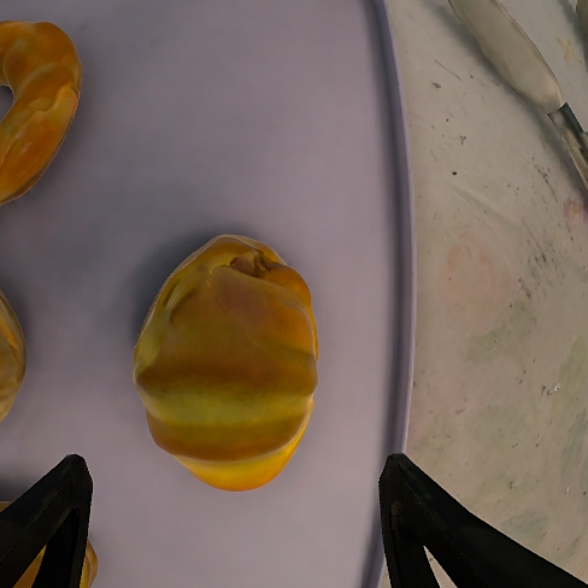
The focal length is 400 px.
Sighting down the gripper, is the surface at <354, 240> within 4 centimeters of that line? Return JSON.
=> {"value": false}
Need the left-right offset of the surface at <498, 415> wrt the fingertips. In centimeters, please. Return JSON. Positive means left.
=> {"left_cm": -13.5}
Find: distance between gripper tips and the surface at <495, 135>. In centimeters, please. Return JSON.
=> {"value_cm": 20.4}
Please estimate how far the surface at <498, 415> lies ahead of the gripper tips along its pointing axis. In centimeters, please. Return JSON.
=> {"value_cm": 5.6}
